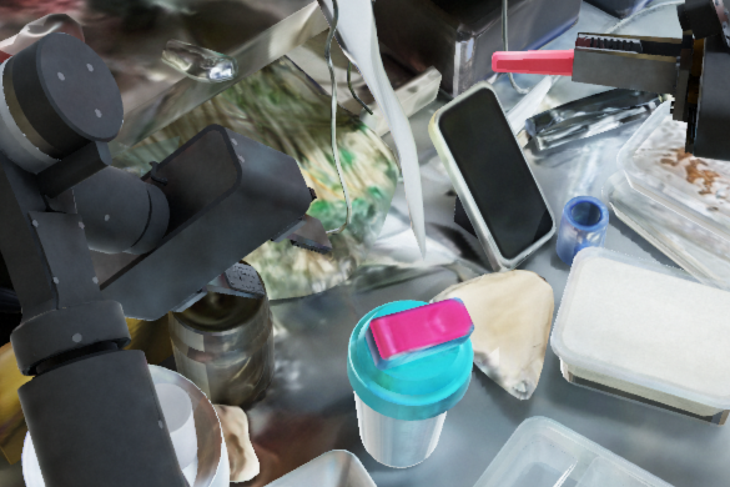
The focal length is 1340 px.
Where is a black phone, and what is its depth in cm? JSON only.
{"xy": [478, 118], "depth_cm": 116.7}
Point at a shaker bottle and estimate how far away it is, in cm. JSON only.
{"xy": [433, 371], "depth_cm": 96.2}
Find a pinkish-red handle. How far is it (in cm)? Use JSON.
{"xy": [519, 65], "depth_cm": 86.1}
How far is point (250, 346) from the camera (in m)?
1.045
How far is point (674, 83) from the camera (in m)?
0.829
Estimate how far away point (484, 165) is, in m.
1.169
